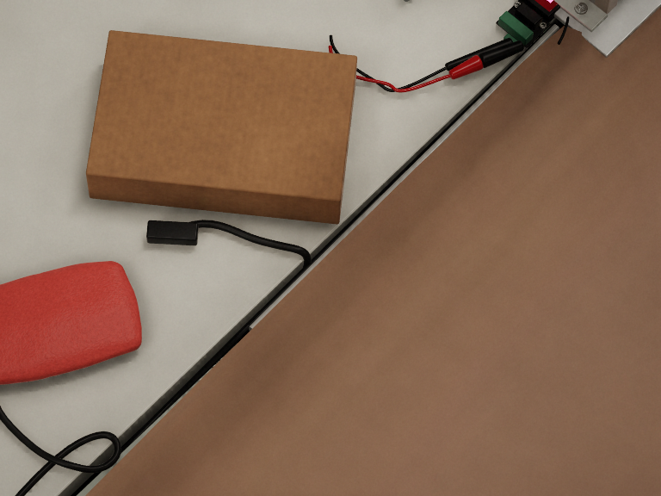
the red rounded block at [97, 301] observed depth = 2.0 meters
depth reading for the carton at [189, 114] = 2.0 meters
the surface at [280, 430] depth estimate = 2.0 meters
